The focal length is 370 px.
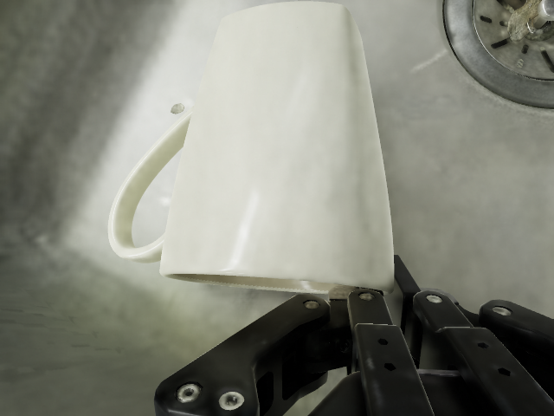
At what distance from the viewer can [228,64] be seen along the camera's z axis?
14.1 centimetres

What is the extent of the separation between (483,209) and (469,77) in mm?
73

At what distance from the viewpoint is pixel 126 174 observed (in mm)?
225

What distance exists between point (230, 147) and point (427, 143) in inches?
4.94

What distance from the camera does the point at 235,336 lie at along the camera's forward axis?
100mm

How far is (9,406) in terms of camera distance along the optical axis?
4.85 inches

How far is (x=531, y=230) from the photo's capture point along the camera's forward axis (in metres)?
0.19

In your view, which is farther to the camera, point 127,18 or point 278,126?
point 127,18

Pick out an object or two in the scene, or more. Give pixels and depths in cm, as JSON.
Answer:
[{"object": "cream mug", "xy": [276, 125], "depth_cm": 12.2}]

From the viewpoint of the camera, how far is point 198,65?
224 millimetres

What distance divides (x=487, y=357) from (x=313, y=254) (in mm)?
49

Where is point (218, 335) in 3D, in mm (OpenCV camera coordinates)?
(-32, 70, 202)

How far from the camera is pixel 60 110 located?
233 millimetres

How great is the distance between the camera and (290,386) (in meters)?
0.11

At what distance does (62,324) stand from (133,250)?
59mm

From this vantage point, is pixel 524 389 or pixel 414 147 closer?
pixel 524 389

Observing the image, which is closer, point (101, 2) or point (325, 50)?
point (325, 50)

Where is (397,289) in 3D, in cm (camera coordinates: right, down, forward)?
(4.4, 3.0, 13.6)
